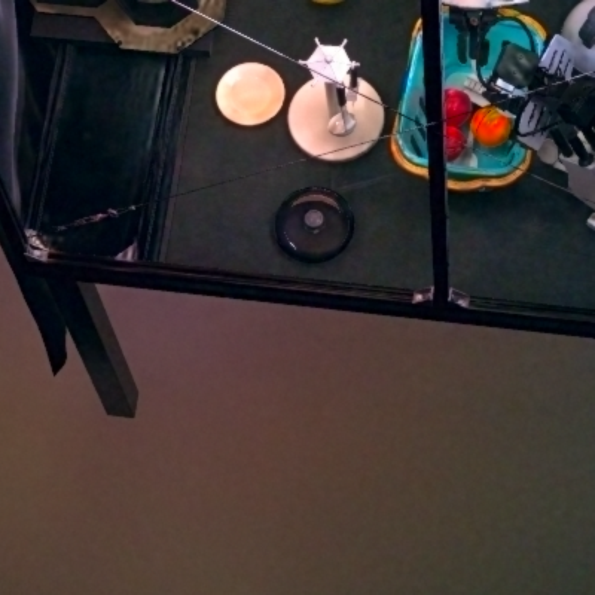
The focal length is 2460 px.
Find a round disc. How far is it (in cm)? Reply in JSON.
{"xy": [258, 103], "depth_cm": 360.2}
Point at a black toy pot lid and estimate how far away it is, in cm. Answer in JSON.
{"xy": [322, 223], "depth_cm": 350.9}
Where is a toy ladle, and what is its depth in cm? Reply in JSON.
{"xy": [347, 118], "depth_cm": 348.3}
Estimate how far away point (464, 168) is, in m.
3.389
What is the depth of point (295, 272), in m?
3.508
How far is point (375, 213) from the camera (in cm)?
352.3
